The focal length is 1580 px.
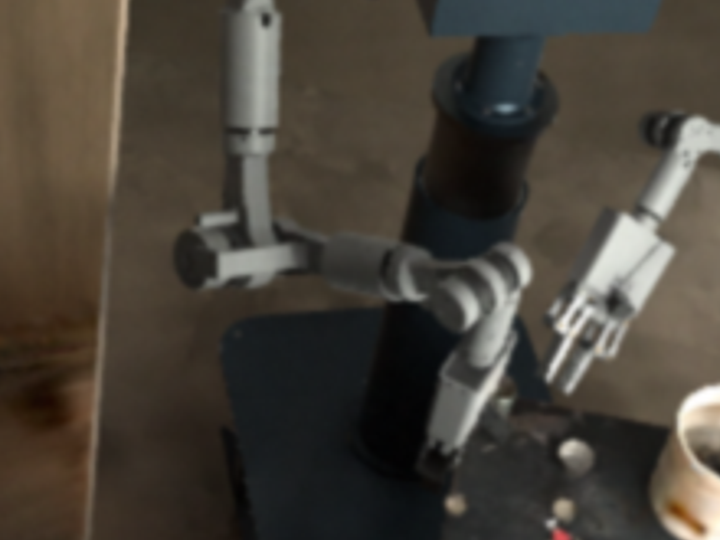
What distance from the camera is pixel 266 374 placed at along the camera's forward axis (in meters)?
2.549

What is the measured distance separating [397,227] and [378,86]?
16.60 inches

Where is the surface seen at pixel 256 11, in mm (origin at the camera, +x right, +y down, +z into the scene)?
(-100, -252, 1548)

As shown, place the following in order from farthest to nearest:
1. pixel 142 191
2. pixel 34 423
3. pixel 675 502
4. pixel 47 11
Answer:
pixel 142 191 → pixel 34 423 → pixel 675 502 → pixel 47 11

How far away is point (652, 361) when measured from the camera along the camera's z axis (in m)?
3.023

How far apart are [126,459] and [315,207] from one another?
28.21 inches

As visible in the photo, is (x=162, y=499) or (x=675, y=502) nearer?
(x=675, y=502)

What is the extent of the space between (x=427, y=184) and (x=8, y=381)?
591mm

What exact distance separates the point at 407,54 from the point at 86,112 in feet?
6.793

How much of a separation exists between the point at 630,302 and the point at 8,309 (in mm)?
700

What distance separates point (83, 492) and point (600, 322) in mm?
689

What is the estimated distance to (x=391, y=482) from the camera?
2.440 m

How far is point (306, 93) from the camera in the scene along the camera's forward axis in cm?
339.8

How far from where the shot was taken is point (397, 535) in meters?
2.377

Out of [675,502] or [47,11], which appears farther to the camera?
[675,502]

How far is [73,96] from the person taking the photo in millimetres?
1513

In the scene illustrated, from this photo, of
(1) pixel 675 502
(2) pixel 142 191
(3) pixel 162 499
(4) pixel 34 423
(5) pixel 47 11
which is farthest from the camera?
(2) pixel 142 191

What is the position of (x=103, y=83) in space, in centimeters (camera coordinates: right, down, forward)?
(-24.0, -17.4, 149.6)

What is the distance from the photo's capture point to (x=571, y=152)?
11.141ft

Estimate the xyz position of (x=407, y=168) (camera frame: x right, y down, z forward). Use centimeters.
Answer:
(9.9, -21.1, 328.7)

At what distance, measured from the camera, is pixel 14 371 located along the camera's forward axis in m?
1.840

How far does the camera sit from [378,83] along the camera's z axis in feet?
11.333

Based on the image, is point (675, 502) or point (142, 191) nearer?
point (675, 502)
